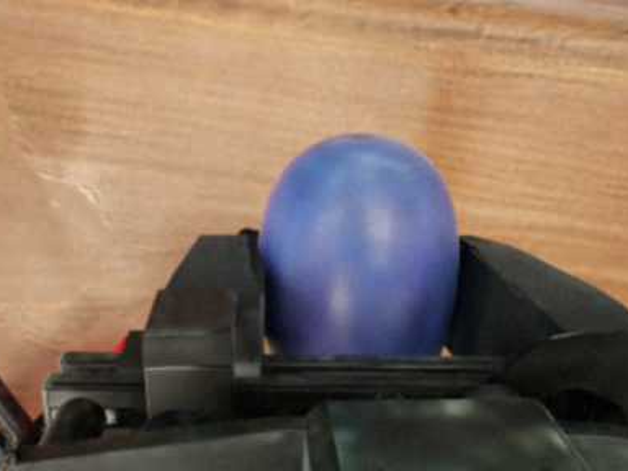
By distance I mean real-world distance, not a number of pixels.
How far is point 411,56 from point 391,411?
140mm

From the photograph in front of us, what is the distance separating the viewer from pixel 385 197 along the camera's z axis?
0.099m

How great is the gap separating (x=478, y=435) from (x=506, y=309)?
1.54 inches

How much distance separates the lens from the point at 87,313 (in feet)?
0.689

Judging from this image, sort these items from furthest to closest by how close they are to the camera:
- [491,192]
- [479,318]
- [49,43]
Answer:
[491,192] > [49,43] > [479,318]

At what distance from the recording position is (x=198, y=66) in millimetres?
182

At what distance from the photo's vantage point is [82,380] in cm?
8.3

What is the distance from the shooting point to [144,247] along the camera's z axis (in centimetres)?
20.2

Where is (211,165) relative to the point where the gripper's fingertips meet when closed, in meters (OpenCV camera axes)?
(-0.041, -0.030, 0.062)

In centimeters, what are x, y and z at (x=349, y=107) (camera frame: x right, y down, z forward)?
(1.1, -4.0, 18.8)

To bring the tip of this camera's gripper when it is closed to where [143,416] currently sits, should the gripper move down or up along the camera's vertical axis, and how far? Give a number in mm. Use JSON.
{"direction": "down", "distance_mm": 18}

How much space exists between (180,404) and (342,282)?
0.033 meters

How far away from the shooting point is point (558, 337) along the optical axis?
74 millimetres

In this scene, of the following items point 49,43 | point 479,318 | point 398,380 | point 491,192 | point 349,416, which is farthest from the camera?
point 491,192

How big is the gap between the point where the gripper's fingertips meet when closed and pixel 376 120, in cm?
7.4

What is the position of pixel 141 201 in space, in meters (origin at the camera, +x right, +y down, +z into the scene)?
(-0.056, -0.011, 0.197)

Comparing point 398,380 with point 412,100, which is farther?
point 412,100

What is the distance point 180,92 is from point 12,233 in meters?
0.075

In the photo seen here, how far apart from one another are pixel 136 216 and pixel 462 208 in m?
0.107

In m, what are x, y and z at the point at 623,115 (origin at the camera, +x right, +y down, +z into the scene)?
(0.097, -0.038, 0.192)

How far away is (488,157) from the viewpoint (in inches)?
7.68

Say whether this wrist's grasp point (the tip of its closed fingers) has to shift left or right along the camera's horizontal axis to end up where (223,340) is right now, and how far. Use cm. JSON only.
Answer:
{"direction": "left", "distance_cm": 2.0}

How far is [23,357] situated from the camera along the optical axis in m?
0.215

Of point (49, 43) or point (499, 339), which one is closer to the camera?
point (499, 339)

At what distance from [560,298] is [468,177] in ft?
0.352

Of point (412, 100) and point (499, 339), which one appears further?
point (412, 100)

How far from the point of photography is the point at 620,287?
0.213 metres
